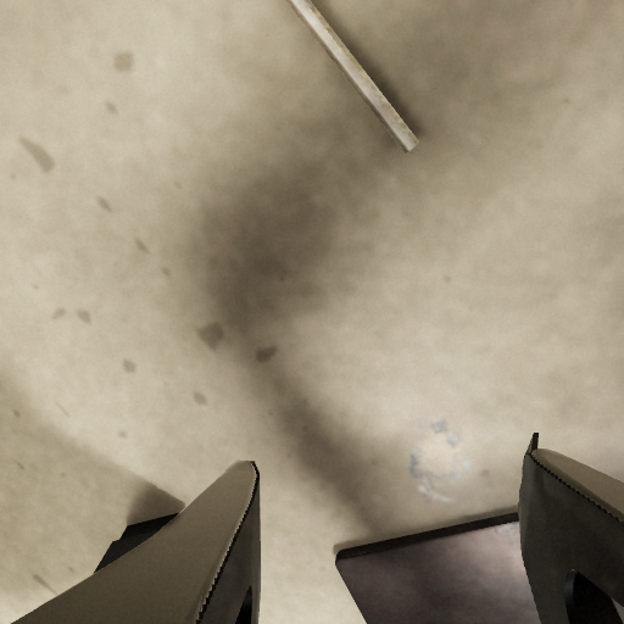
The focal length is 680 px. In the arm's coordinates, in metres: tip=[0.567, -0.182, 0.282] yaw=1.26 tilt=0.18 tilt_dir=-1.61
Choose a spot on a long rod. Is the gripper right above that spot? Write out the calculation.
Long rod: at (333, 44)
Where the gripper would land: (425, 165)
Offset right in the image ≈ -0.039 m
Offset up in the image ≈ 0.048 m
Image right, in the arm's axes = (cos(yaw), sin(yaw)) = (cos(1.26), sin(1.26)) = (0.306, 0.952)
Image up, in the arm's axes = (-sin(yaw), cos(yaw)) = (-0.952, 0.306)
Move = offset right × image right + offset up × image up = -0.039 × (0.306, 0.952) + 0.048 × (-0.952, 0.306) = (-0.058, -0.022) m
Target = tip + move = (0.567, -0.182) + (-0.058, -0.022) = (0.509, -0.204) m
Length of the move = √((-0.058)² + (-0.022)²) = 0.062 m
Lined up (within 0.02 m)? 0.062 ≥ 0.02, so no
